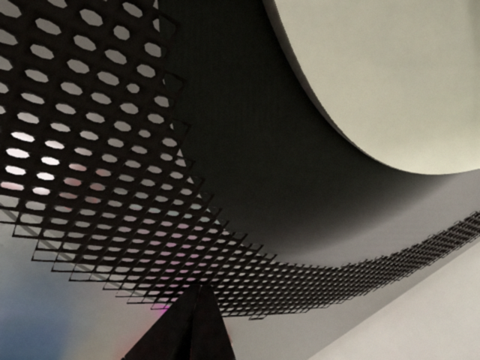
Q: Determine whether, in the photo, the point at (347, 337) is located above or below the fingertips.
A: below
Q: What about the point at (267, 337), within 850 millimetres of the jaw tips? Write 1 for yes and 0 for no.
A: 1
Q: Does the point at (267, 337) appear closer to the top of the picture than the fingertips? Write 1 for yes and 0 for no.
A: 0
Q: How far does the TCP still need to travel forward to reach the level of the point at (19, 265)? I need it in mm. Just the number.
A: 72
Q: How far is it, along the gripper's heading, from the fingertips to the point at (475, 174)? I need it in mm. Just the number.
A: 36
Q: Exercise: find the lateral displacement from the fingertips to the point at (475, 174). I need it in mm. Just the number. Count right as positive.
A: 121
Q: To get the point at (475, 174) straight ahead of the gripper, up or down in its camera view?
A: up
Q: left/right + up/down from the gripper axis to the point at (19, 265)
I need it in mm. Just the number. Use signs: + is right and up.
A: (-148, -58)
